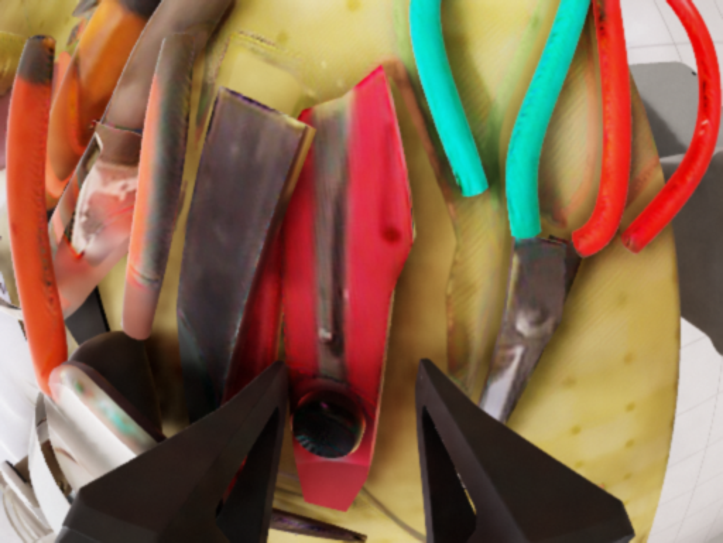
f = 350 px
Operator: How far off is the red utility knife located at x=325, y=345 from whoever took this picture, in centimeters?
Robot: The camera is 10.5 cm from the red utility knife located at x=325, y=345.
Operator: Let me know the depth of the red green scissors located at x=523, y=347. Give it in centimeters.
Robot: Estimated at 9.9 cm.
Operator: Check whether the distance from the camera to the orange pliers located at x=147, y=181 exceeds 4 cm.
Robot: yes
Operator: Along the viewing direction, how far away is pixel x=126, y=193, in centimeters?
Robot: Around 9.9 cm.
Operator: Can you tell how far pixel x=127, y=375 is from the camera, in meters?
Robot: It's 0.113 m away.
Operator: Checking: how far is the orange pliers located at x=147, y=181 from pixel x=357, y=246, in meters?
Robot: Just about 0.060 m.
